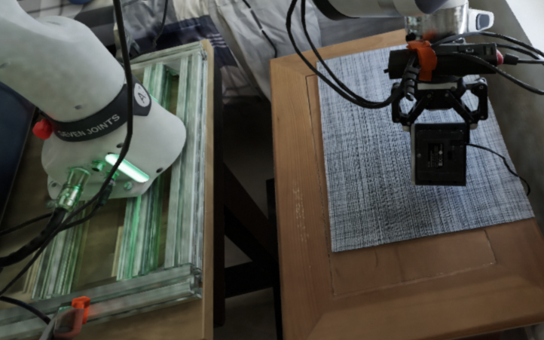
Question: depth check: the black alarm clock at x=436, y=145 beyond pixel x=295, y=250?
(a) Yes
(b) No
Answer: (b) No

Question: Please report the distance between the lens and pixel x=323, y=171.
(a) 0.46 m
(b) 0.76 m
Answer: (b) 0.76 m

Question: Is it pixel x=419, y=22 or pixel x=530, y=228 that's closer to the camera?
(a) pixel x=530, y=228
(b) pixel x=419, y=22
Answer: (b) pixel x=419, y=22

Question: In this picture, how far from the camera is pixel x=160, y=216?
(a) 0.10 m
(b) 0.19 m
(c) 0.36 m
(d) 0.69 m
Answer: (d) 0.69 m

